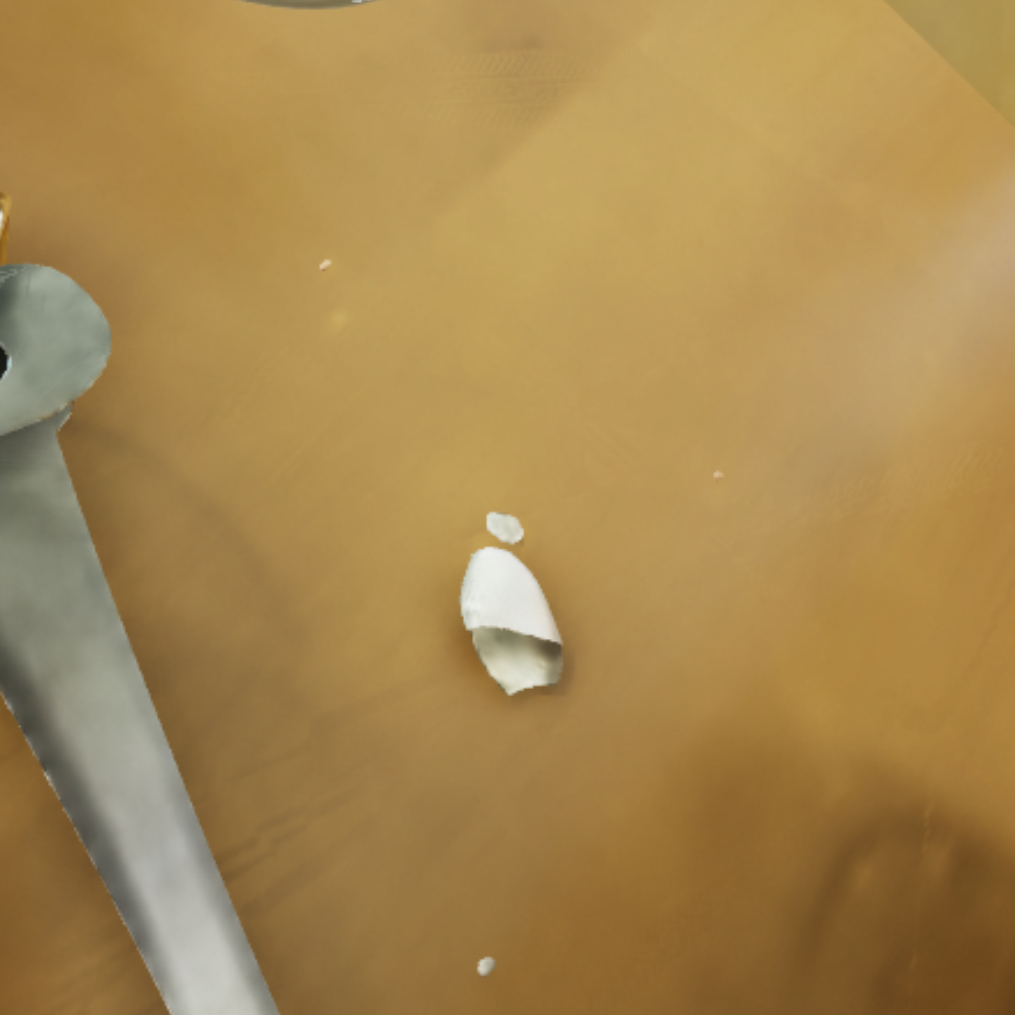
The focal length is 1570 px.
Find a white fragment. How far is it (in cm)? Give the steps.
Pixel: (515, 610)
Endpoints: (480, 549), (535, 685)
Size in pixels = sqrt((535 - 480)^2 + (685 - 549)^2) = 147 px
Real size: about 2.0 cm
Depth = focal length * real size / size in pixels = 1570 * 2.0 / 147 = 21.4 cm
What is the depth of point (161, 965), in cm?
13.9
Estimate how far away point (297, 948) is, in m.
0.184
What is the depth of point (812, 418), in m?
0.260
